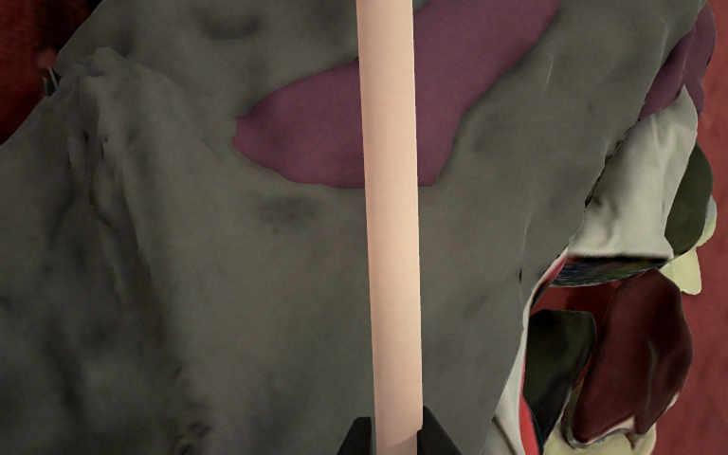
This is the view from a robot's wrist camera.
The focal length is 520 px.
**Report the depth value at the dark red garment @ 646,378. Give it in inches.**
It's roughly 19.5 in from the lens.

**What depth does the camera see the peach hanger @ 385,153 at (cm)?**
That's 8.0 cm.

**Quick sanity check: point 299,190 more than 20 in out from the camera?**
no

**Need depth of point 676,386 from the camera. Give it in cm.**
I'd estimate 53.0 cm.

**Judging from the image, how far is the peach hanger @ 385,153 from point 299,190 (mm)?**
My estimate is 164 mm.

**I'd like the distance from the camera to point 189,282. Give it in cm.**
About 21.2 cm.

